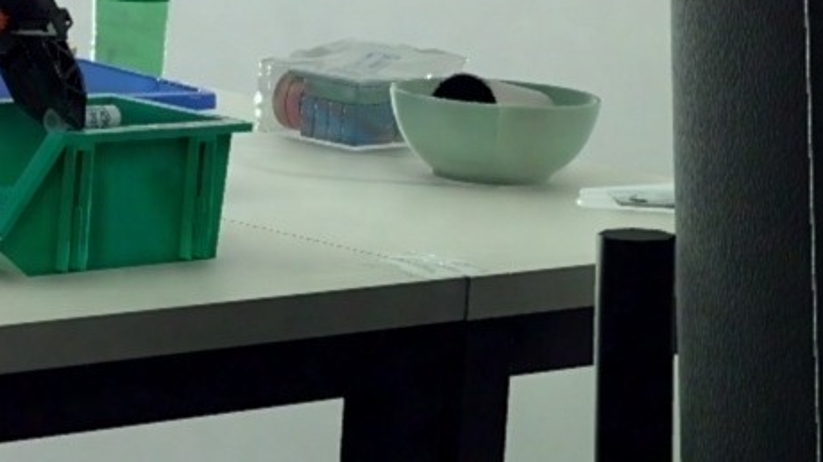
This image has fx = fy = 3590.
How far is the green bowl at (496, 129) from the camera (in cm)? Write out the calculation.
True size ≈ 12.5 cm
Edge pixels: (397, 124), (588, 140)
Apparent size = √((588 - 397)² + (140 - 124)²) = 192 px
Distance = focal length × true size / apparent size = 3590 × 12.5 / 192 = 233.7 cm
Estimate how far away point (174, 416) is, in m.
1.889
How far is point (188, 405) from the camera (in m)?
1.895
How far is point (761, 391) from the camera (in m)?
1.663
